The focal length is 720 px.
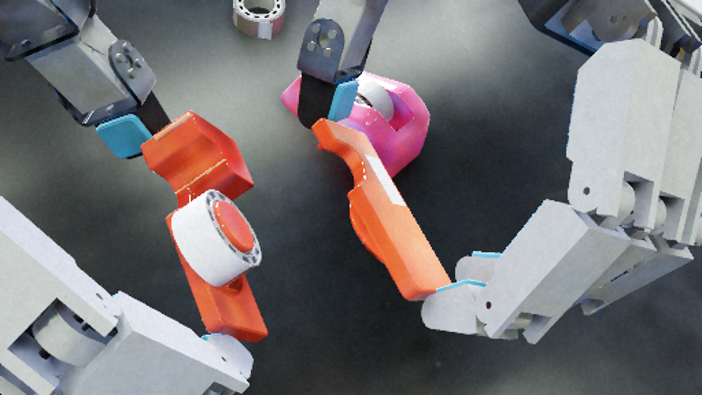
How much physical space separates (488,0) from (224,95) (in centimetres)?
25.3

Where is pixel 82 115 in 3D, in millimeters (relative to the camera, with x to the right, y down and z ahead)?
(-117, -36, 314)

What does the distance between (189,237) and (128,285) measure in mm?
193

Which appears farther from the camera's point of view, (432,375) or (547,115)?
(547,115)

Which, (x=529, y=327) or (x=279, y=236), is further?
(x=279, y=236)

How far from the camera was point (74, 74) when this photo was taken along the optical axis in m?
0.292

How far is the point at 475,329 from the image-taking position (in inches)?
10.79

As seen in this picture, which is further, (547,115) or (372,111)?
(547,115)

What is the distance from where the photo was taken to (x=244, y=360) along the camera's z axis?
0.862 feet

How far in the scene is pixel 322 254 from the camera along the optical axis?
470 millimetres

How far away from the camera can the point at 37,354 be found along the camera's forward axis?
195mm

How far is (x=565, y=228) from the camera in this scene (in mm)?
249

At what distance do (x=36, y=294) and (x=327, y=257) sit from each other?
29.3 centimetres

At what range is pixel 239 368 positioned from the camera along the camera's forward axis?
0.817 ft

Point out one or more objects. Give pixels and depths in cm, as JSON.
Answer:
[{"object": "white hollow cylinder", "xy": [211, 242], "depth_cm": 26.5}, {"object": "tape roll", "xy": [276, 13], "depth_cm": 55.9}]

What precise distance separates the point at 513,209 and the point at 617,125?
0.273 m

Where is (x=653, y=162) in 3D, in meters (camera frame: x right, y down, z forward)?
(0.105, -0.012, 0.250)

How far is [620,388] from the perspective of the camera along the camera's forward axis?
0.449m
